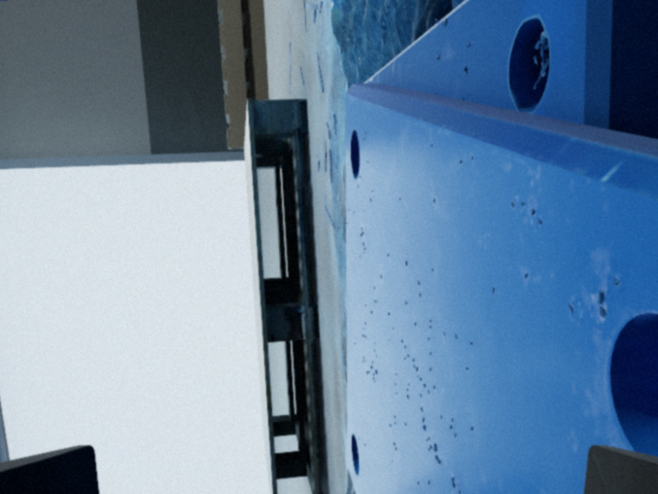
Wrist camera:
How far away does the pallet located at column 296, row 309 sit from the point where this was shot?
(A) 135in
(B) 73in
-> (B) 73in
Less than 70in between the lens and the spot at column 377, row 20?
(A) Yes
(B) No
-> (A) Yes
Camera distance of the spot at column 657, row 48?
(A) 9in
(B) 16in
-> (A) 9in
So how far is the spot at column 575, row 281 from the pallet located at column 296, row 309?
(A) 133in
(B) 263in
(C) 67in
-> (C) 67in
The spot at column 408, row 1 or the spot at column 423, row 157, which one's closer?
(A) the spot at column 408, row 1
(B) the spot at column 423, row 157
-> (B) the spot at column 423, row 157
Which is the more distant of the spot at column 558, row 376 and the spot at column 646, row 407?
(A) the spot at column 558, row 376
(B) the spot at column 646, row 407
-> (A) the spot at column 558, row 376
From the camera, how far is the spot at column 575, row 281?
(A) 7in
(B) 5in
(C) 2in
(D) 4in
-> (A) 7in
